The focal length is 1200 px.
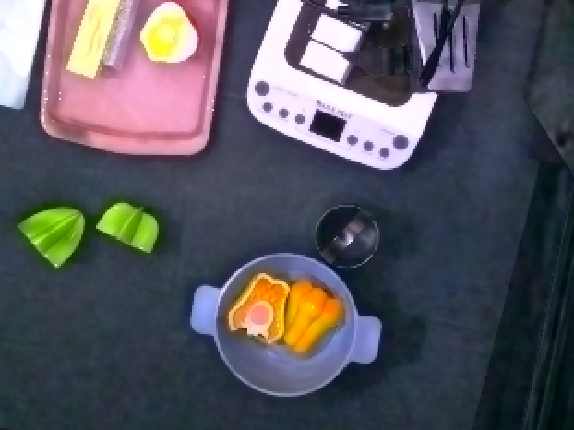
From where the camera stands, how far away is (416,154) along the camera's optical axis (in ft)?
3.372

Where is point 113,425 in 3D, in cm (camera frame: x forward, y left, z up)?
(107.6, 15.1, -18.4)

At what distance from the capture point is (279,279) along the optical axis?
1027 mm

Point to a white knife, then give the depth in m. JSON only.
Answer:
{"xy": [8, 82], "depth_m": 1.066}

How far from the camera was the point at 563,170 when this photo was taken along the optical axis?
1.014 meters

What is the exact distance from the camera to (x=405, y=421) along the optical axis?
3.420 feet

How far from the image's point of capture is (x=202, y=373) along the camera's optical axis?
1.063 m

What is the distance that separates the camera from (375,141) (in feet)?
3.288

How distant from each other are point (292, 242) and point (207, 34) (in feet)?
0.639

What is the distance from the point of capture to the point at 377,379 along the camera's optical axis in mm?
1043

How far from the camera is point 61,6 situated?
3.447ft

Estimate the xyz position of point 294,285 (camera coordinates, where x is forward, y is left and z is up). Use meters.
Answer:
(1.031, -0.007, -0.060)

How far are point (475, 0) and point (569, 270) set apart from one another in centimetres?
29.7
